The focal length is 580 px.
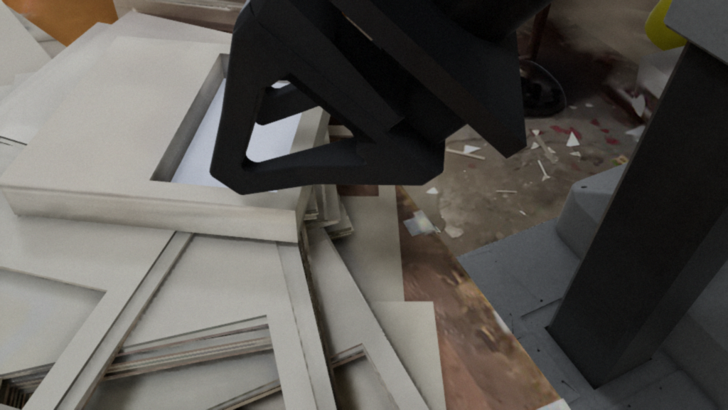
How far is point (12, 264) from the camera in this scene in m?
0.228

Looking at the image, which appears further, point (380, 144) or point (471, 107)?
point (380, 144)

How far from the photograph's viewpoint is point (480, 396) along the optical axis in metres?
0.246

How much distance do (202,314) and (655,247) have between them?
632 millimetres

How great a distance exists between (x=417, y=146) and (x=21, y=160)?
0.178 metres

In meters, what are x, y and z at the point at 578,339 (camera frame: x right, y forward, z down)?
(0.330, 0.898, 0.207)

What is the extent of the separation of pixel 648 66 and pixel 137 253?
68.91 inches

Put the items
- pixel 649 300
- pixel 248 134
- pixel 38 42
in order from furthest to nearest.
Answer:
pixel 649 300 > pixel 38 42 > pixel 248 134

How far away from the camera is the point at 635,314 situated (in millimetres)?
765

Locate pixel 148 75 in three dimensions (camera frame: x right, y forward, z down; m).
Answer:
(-0.107, 0.290, -0.064)

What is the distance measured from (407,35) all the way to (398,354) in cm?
16.8

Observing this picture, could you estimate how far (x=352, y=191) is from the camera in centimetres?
32.6

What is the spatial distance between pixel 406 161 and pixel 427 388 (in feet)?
0.408

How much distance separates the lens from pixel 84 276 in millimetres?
224

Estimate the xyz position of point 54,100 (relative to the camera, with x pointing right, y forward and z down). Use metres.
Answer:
(-0.163, 0.307, -0.055)

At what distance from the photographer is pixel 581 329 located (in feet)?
2.891

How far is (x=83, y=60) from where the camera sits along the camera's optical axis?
0.333 metres

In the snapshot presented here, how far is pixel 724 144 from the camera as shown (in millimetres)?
577

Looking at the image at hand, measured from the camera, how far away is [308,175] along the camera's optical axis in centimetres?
18.5

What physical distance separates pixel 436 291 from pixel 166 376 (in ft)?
0.416

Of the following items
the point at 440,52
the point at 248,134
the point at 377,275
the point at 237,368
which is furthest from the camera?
the point at 377,275

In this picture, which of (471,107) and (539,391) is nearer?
(471,107)

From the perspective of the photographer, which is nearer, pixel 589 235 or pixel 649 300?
pixel 649 300
